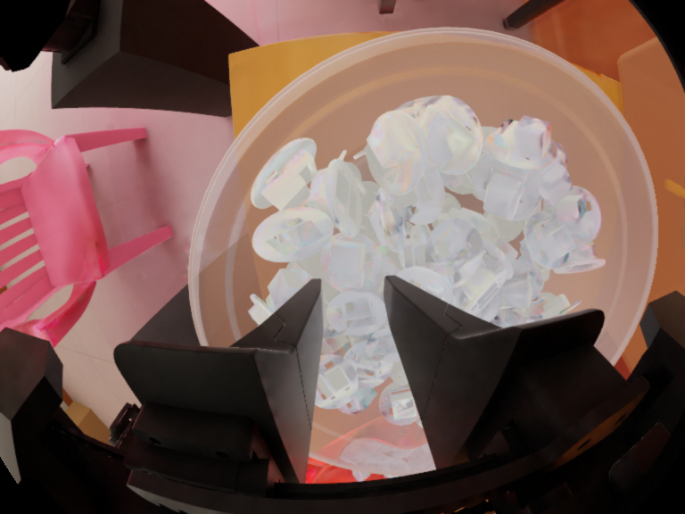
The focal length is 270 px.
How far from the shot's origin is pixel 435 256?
0.146 metres

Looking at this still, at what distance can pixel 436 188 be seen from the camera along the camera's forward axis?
11.1 centimetres

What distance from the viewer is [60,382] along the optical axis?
0.025 m

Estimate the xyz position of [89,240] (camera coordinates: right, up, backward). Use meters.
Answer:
(-0.565, 0.037, -0.424)

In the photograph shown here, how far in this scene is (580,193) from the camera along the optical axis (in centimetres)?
10.3

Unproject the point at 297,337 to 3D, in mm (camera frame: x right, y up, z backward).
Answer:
(-10, -19, -61)

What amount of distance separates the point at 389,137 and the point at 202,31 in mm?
379

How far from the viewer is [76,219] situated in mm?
408

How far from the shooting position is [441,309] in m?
0.073

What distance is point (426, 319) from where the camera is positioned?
6.9 cm

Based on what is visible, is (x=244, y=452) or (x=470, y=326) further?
(x=470, y=326)

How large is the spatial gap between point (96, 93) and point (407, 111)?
350mm

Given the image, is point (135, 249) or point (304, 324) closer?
point (304, 324)

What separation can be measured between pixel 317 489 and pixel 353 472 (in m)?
0.333

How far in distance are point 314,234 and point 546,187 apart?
0.355 ft

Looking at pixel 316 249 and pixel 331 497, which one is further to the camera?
pixel 316 249

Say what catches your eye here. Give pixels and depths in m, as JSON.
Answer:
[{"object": "pink armchair", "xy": [70, 245], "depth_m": 0.447}]

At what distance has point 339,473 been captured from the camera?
0.269 m
